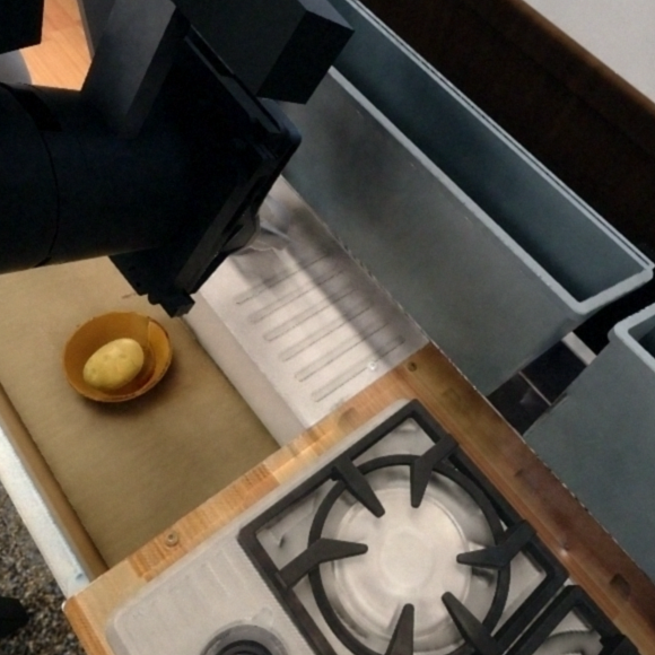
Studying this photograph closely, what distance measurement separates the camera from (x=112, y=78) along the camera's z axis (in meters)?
0.170

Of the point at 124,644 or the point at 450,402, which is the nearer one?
the point at 124,644

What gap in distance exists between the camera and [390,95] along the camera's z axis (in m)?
0.293

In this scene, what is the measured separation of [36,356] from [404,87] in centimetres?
34.9

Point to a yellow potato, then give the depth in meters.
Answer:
[122, 363], 0.411 meters

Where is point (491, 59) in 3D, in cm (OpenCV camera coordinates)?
(12.3, -19.9, 39.9)

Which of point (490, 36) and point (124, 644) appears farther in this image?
point (490, 36)

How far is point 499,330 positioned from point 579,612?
0.174 m

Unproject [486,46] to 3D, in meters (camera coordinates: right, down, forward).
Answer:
(0.118, -0.208, 0.398)

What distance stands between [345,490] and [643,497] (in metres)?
0.156

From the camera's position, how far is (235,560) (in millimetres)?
285

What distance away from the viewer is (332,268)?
1.327 feet

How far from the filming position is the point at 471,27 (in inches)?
15.75

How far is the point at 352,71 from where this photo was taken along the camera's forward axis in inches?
12.12

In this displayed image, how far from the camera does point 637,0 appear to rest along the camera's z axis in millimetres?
180

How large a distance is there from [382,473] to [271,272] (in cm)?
16.8

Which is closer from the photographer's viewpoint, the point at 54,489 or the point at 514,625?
the point at 514,625

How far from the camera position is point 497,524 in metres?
0.299
